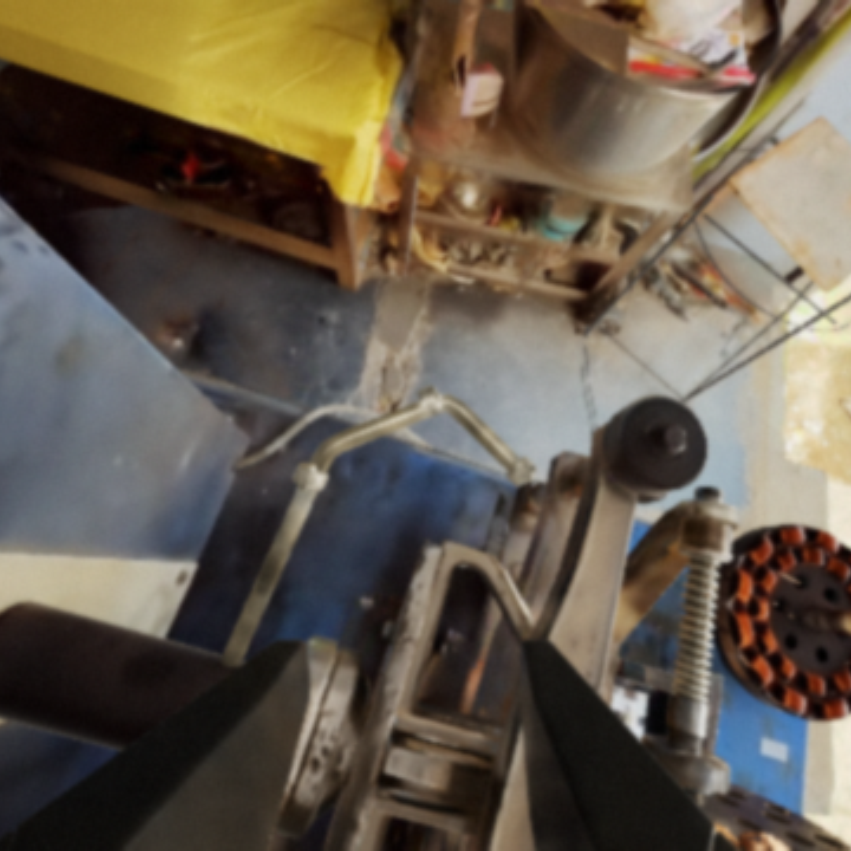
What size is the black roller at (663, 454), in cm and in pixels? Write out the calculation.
True size ≈ 3.5 cm
Opposite edges: (620, 411), (692, 483)
Apparent size = √((692 - 620)² + (483 - 411)²) = 102 px
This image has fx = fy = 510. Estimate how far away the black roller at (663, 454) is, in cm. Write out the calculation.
Distance = focal length × true size / apparent size = 510 × 3.5 / 102 = 17.5 cm
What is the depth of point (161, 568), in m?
0.28
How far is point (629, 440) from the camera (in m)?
0.18
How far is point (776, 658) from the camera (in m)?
0.34
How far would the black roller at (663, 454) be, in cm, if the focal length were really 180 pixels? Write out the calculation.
Distance = focal length × true size / apparent size = 180 × 3.5 / 102 = 6.2 cm
